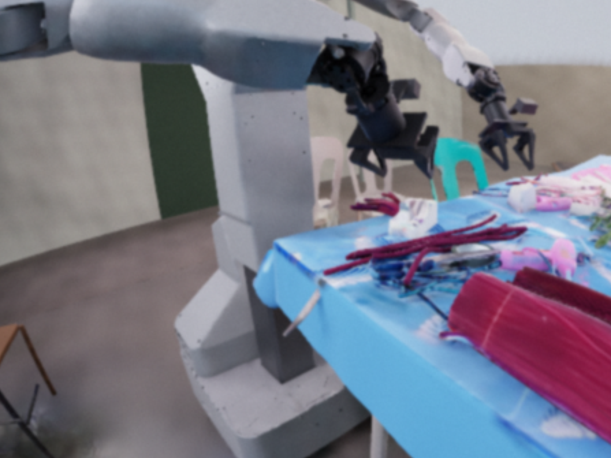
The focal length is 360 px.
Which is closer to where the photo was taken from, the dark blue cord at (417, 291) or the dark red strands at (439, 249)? The dark blue cord.
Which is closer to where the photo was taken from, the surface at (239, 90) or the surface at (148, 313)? The surface at (239, 90).
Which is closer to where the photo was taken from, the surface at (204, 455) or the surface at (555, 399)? The surface at (555, 399).
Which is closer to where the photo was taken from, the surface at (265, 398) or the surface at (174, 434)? The surface at (265, 398).
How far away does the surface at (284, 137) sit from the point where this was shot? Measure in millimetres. 755 mm.
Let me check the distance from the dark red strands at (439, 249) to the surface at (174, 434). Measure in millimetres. 1067 mm.
